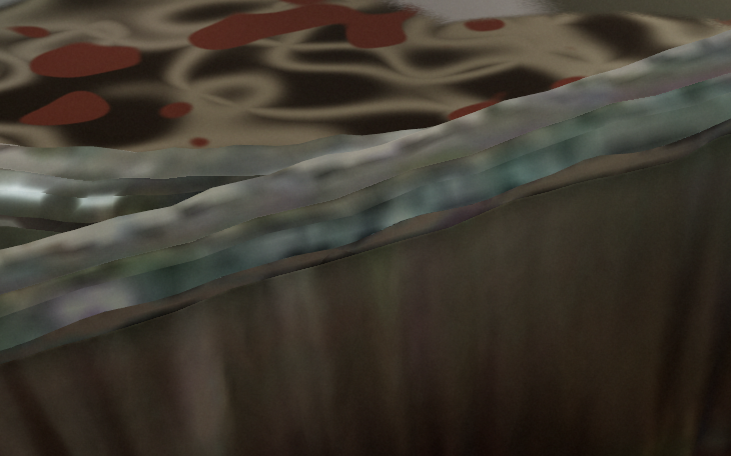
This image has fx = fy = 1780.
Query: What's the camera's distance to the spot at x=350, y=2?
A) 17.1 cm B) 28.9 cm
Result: B
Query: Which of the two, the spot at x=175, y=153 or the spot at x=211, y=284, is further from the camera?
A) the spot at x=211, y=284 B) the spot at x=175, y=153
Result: B
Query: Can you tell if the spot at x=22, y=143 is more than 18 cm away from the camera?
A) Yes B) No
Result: A
